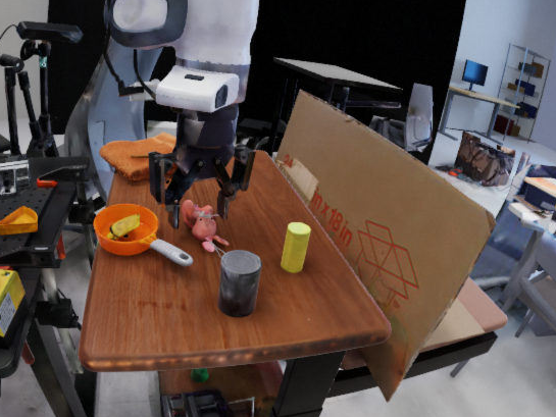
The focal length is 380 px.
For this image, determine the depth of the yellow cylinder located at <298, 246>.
Roughly 465 mm

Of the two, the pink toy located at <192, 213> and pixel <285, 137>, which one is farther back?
Pixel <285, 137>

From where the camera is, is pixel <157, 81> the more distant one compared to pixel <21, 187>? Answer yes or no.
No

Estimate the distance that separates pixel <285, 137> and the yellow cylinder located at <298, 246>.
Roughly 460 mm

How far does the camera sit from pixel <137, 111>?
Roughly 1259 mm

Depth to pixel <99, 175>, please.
Roughly 1144 mm

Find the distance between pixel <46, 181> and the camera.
Roughly 602 mm

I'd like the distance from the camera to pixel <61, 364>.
Roughly 691 mm

